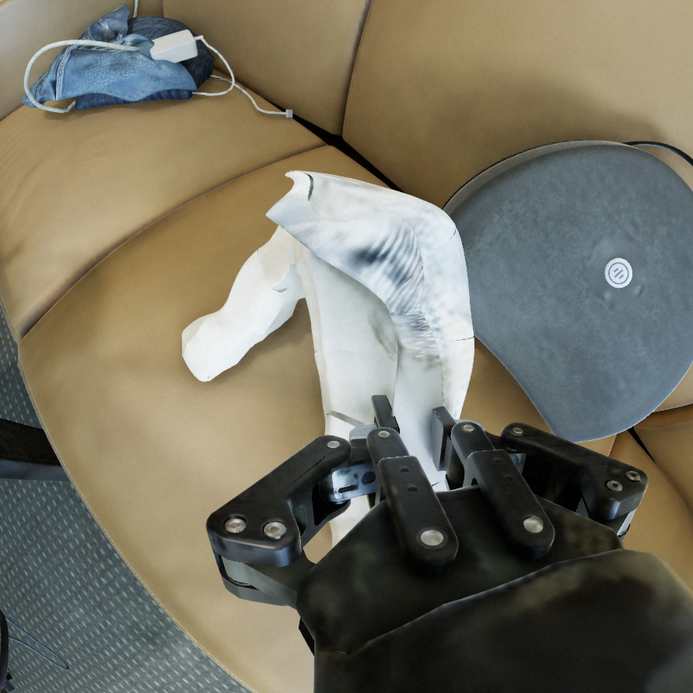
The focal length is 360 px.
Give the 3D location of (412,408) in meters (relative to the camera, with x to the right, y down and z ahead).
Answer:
(0.027, 0.026, 0.147)

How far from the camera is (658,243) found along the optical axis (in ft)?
0.554

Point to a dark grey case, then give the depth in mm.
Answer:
[551,219], 208 mm

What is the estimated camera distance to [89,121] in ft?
1.220

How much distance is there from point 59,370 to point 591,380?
1.538 ft

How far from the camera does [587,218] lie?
0.193 m

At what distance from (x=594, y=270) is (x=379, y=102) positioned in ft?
1.036

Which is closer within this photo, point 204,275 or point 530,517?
point 530,517

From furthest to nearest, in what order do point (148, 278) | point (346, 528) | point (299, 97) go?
point (299, 97) > point (148, 278) > point (346, 528)

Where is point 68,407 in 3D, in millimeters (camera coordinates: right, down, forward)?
(-257, 60, 261)

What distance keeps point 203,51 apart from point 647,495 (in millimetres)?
967

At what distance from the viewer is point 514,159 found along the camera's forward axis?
0.224 meters

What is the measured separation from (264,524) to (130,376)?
9.97 inches

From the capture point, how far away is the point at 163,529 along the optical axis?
24.1 cm

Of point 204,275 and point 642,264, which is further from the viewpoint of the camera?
point 204,275

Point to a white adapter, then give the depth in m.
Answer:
[180, 47], 0.350 m

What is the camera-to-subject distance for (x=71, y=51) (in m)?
0.279

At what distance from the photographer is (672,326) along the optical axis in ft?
0.595

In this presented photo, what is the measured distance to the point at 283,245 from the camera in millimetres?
223
